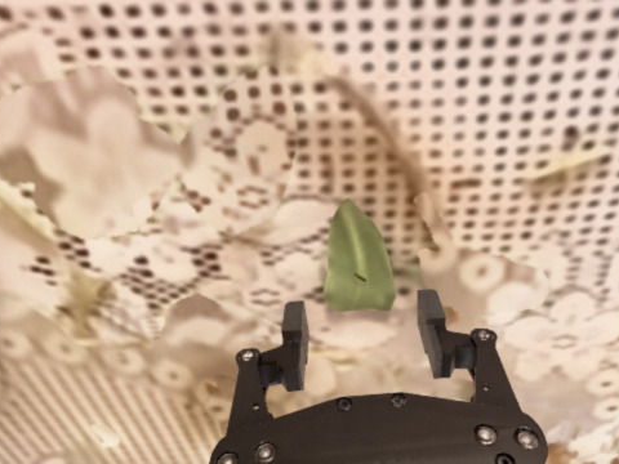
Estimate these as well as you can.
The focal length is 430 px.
**Would point (439, 348) be more than 300mm from the camera in this shot? (yes/no)**
No.

**From the camera, how far is the small pointed leaf near (369, 267)? (in millimeters)**
Approx. 189mm.

**From the camera's point of view, is point (324, 446) more than 90mm away? (yes/no)**
Yes.

